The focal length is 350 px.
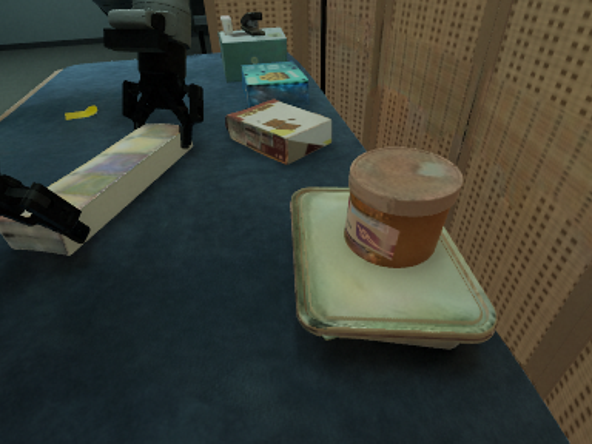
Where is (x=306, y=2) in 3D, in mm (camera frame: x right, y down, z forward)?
(33, -724, 1164)

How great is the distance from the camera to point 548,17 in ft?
1.81

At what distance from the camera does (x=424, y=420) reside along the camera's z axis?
26.2 cm

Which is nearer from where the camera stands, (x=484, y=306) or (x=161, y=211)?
(x=484, y=306)

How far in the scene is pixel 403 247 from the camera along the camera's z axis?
295 mm

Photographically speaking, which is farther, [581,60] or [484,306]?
[581,60]

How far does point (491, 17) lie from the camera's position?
2.212 ft

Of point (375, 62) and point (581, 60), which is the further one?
point (375, 62)

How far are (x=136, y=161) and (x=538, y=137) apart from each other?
0.65m

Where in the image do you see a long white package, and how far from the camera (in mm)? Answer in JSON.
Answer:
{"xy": [121, 165], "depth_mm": 500}

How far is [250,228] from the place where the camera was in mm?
448

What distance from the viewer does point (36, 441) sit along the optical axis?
26.0 centimetres

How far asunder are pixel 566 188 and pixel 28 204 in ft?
2.30

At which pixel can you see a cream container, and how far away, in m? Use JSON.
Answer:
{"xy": [447, 344], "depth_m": 0.297}

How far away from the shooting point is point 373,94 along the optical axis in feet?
3.67

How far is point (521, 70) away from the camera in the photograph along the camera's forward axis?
617 millimetres

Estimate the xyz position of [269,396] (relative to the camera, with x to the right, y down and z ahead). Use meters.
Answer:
(-0.021, 0.138, 0.280)

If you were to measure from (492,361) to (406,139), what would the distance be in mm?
829

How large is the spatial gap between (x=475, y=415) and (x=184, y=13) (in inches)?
25.03

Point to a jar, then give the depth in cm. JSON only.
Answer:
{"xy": [373, 241], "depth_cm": 30.1}
